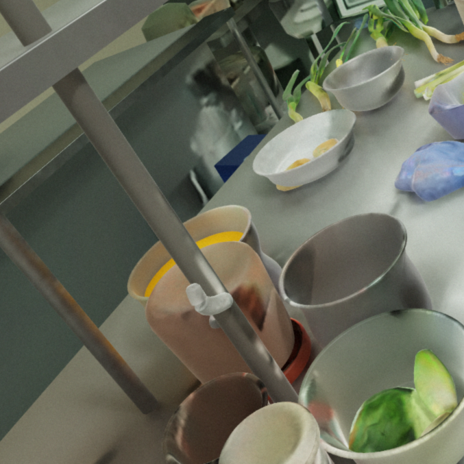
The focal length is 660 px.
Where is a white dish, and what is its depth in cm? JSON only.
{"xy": [297, 139], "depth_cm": 131.0}
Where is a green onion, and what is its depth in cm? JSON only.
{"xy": [373, 9], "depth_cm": 172.1}
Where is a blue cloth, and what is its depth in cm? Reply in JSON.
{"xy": [431, 177], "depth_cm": 93.6}
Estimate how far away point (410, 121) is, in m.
1.21
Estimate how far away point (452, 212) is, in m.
0.92
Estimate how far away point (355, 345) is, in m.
0.69
